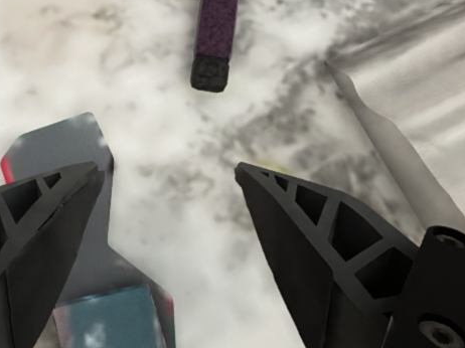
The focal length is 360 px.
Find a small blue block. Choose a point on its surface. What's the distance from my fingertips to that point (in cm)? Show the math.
Where the fingertips would meet: at (169, 174), depth ≈ 12.6 cm
Small blue block: at (87, 340), depth ≈ 14.5 cm
Forward = object depth - fingertip depth = 14.5 - 12.6 = 1.9 cm
Right of the fingertips ≈ -3.4 cm
Down from the fingertips ≈ 7.1 cm
Distance = sqrt(forward^2 + right^2 + down^2) = sqrt(1.9^2 + (-3.4)^2 + 7.1^2) = 8.1 cm
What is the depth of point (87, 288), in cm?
15.7
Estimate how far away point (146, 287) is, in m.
0.15
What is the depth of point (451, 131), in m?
0.16
